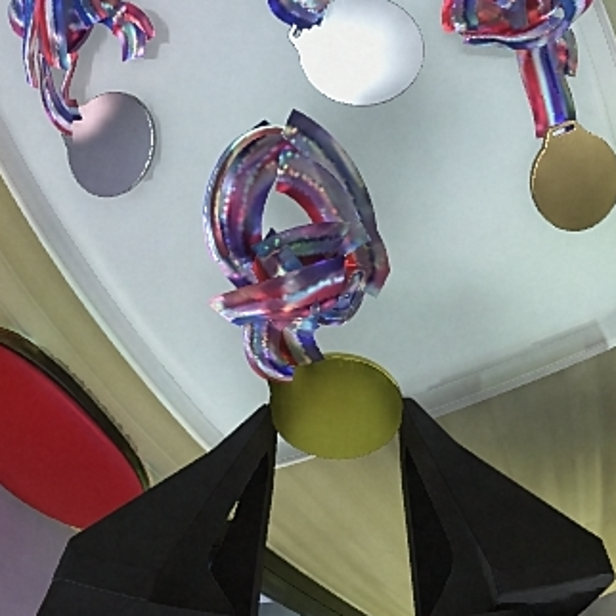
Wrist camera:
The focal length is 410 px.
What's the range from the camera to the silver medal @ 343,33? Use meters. 0.109
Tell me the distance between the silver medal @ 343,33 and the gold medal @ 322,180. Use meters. 0.072
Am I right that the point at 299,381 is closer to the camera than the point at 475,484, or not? no
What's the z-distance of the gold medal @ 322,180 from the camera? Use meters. 0.075
